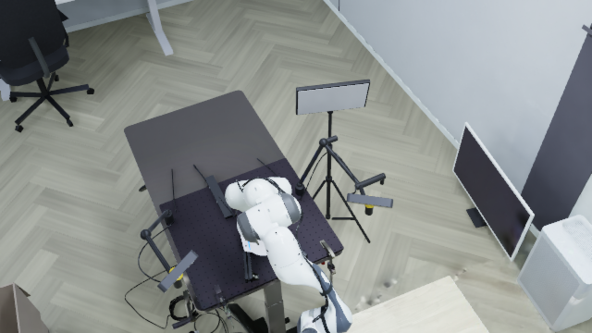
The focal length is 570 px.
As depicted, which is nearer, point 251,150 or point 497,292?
point 251,150

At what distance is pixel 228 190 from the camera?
7.187ft

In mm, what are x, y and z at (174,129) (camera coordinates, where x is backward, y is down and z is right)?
(-3019, -192, -641)

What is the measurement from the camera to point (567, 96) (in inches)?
111.77

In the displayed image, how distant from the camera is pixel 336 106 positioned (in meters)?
2.832

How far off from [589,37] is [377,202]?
1.325 m

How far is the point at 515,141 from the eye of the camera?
10.936 ft

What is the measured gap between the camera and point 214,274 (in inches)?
95.24

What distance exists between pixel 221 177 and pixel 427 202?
1.499 metres

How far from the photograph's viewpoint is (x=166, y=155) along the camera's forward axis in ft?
9.503

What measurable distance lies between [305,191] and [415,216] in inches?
45.26

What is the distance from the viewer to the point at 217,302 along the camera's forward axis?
2.330 m

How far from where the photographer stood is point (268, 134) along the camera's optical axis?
297.7 cm

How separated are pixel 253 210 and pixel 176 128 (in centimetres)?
129.7

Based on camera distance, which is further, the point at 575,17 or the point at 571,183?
the point at 571,183

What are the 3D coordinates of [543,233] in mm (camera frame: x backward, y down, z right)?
(-2880, 337, 1243)

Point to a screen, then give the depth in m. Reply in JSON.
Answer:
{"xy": [506, 226], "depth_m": 3.148}

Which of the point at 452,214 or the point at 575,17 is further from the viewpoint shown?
the point at 452,214
